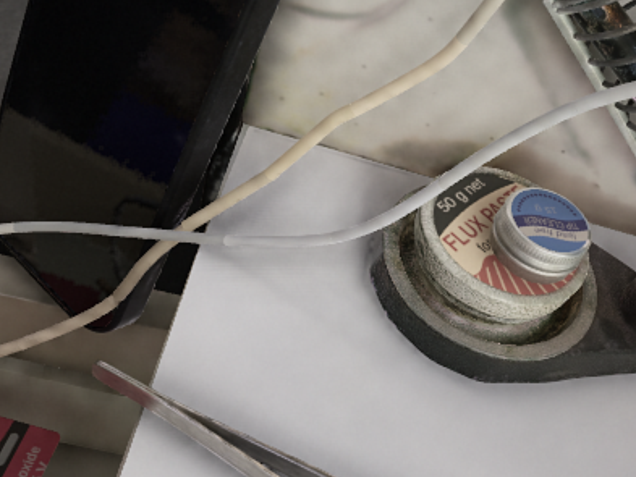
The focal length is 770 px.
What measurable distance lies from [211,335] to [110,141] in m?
0.082

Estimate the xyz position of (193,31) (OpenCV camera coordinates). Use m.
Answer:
(-0.036, -0.060, 0.227)

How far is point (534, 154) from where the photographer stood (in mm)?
263

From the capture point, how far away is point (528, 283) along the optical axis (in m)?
0.219

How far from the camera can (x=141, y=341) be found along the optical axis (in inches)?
12.28

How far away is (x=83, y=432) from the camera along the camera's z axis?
35.7cm

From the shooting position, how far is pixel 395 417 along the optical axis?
21.0 cm

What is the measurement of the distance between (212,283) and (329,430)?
55 mm

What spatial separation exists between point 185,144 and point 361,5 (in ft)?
0.223

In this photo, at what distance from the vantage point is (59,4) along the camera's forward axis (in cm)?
25.8

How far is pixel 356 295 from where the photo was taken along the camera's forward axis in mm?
235

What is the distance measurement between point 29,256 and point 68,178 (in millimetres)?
42

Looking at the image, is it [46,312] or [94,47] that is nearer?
[94,47]

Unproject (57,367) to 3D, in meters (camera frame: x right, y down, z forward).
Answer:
(-0.108, 0.054, 0.331)

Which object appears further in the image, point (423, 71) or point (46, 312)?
point (46, 312)

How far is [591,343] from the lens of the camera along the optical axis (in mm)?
227

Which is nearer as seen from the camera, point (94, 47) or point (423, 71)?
point (423, 71)
